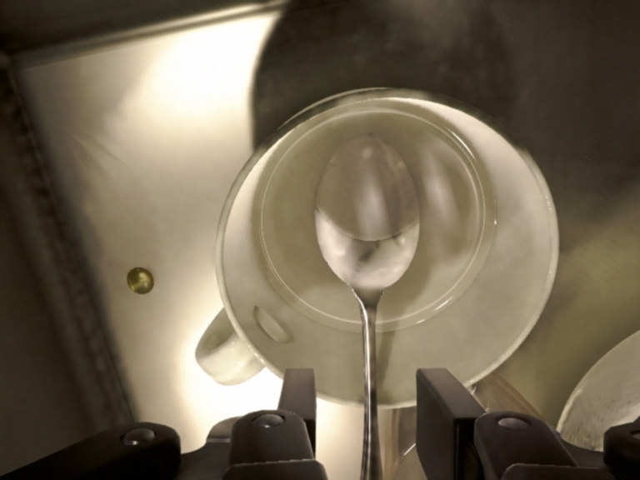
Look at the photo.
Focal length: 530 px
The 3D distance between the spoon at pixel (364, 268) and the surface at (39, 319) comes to 147 mm.
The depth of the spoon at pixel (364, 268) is 206 mm.
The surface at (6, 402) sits 207 mm from the camera.
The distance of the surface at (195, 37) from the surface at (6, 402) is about 165 mm.
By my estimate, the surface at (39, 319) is 235 mm from the camera.
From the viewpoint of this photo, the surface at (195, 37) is 220 mm away.
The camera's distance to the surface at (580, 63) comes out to 224 mm.
